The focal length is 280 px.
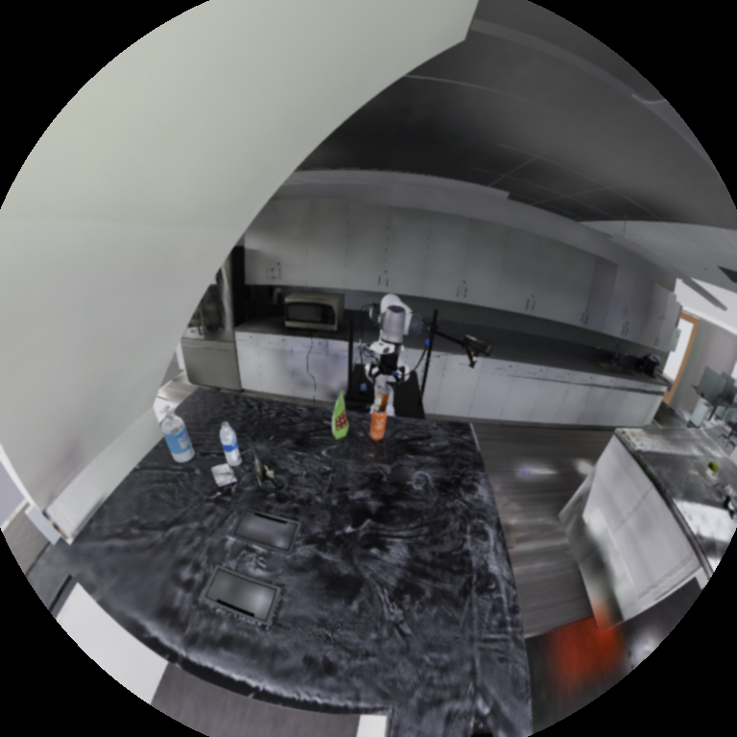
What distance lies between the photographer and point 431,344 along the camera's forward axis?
1.812 meters

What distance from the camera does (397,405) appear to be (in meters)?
1.991

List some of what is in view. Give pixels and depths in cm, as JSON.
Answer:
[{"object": "table flap lid", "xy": [281, 532], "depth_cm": 77.2}, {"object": "large pump bottle", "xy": [170, 429], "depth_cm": 88.6}, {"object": "small water bottle", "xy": [230, 439], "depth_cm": 95.0}]

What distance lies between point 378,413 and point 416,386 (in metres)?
1.147

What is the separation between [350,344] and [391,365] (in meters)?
0.747

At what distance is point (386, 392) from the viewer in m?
1.163

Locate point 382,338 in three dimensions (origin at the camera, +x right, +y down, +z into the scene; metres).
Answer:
(0.055, -0.119, 1.086)

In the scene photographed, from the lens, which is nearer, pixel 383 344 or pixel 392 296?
pixel 383 344

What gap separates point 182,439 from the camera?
0.936 m

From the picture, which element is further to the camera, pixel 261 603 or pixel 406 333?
pixel 406 333

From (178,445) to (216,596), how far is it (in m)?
0.633

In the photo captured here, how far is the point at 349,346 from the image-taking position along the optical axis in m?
1.822

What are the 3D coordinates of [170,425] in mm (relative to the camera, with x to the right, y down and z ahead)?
(-791, 228, 892)

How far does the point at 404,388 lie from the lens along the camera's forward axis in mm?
2237

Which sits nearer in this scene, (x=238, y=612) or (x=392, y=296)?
(x=238, y=612)

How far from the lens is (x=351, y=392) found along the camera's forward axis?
6.772 feet

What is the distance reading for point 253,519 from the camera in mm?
797

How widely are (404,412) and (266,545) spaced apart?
4.468 ft
